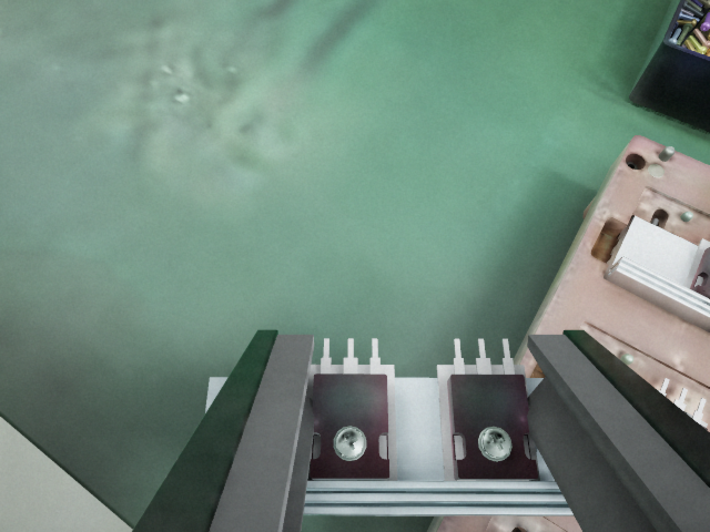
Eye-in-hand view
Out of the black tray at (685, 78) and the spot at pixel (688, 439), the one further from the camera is the black tray at (685, 78).
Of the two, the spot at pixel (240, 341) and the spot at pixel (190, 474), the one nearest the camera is the spot at pixel (190, 474).
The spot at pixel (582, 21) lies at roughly 27.0 cm from the camera.
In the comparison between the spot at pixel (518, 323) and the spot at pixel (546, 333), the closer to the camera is the spot at pixel (546, 333).
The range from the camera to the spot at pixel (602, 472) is 8.3 cm.
